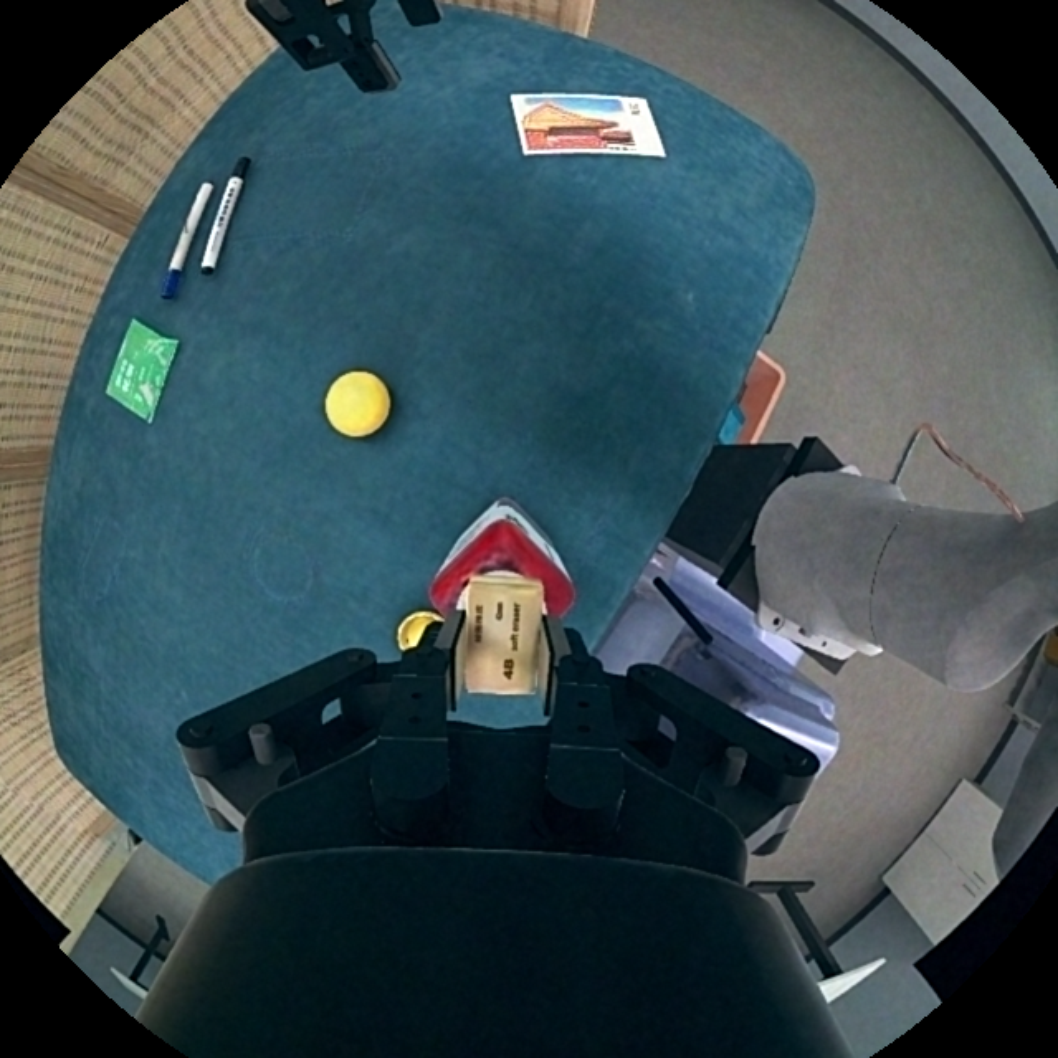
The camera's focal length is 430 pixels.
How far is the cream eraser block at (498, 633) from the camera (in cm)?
15.1
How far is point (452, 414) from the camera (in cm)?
33.9
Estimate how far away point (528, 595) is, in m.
0.148
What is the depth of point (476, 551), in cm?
20.4
